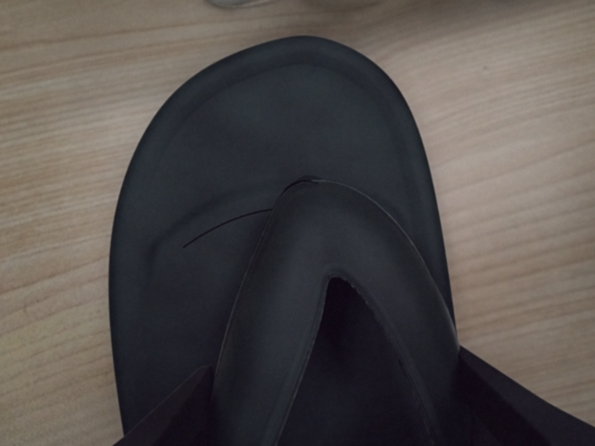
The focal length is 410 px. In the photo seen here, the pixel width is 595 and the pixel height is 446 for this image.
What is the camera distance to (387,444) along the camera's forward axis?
0.422 ft

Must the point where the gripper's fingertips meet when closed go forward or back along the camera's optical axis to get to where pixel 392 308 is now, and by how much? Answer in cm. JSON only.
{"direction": "back", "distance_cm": 1.7}

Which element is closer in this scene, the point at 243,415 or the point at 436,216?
the point at 243,415

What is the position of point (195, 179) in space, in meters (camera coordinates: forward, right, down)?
(0.143, -0.035, -0.015)

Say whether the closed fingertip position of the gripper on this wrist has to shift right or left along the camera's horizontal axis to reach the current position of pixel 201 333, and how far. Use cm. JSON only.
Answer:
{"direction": "left", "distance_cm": 4.0}

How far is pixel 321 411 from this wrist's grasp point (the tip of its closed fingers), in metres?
0.031

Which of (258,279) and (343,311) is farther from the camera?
(343,311)

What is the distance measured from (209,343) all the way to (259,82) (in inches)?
3.50

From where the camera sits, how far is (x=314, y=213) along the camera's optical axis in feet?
0.330

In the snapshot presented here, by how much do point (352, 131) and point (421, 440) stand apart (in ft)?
0.336

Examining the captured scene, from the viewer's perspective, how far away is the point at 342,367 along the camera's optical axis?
5.21 inches

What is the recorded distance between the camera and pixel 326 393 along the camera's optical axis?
13.2 centimetres

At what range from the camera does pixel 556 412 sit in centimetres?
6.7

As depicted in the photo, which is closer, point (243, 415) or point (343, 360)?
point (243, 415)

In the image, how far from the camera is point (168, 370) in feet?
0.444

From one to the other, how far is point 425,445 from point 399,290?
0.068m

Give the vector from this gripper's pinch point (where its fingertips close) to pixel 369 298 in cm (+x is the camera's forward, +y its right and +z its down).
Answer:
(-1.6, 0.8, -2.2)

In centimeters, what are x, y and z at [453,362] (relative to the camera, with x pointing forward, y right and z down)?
(9.1, 3.5, 3.1)

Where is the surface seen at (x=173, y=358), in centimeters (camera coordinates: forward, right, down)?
(13.6, -4.0, 4.4)

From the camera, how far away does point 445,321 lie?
0.309ft

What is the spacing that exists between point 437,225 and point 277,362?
0.072m

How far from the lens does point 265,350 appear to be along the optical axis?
0.297 feet

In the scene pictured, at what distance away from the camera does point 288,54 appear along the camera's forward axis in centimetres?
13.8

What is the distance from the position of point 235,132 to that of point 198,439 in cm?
9.3

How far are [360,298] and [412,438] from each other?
0.151 feet
